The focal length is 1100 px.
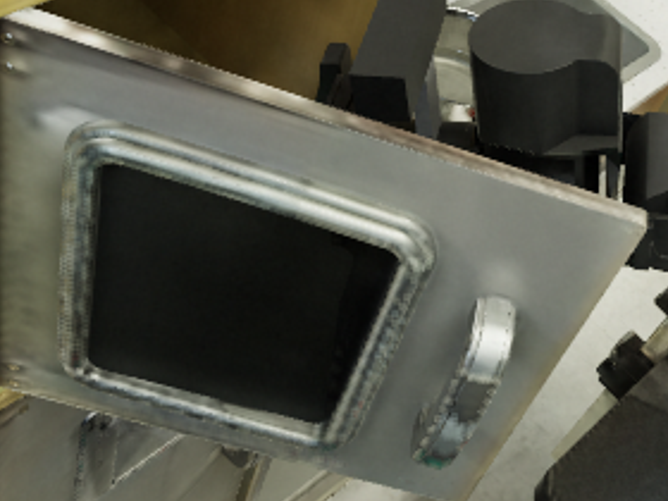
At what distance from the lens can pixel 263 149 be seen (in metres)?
0.417

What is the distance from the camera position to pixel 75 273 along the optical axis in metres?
0.479

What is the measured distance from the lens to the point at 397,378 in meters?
0.510

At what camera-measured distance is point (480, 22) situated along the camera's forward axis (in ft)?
1.666

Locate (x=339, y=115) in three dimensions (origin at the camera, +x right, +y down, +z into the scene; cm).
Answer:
(0.3, -4.9, 40.4)

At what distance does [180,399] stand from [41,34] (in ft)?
0.684

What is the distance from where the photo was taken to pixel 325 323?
489 millimetres

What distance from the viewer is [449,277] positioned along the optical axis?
45.0 centimetres

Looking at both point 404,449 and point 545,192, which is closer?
point 545,192

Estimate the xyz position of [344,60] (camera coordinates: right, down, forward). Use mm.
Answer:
(6, -99, 582)

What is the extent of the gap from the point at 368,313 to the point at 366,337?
12 millimetres

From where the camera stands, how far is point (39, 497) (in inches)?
28.18

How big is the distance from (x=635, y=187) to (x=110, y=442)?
1.268 feet

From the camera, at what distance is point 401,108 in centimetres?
49.2

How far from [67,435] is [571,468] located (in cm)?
30.6
